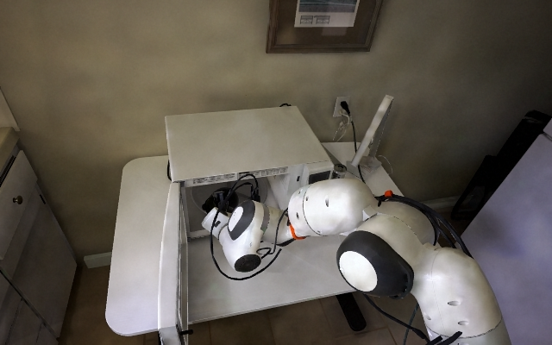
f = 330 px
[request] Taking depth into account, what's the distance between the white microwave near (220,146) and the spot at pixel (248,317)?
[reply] 1.07 meters
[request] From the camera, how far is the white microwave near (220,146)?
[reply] 1.11 meters
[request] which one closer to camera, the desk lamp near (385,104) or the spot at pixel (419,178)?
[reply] The desk lamp near (385,104)
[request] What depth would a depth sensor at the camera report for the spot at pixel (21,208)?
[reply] 1.24 meters
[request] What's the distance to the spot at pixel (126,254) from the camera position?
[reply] 1.12 meters
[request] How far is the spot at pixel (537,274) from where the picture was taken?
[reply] 1.51 meters
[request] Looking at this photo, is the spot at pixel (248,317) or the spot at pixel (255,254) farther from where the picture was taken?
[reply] The spot at pixel (248,317)
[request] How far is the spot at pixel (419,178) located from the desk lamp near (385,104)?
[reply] 1.07 meters
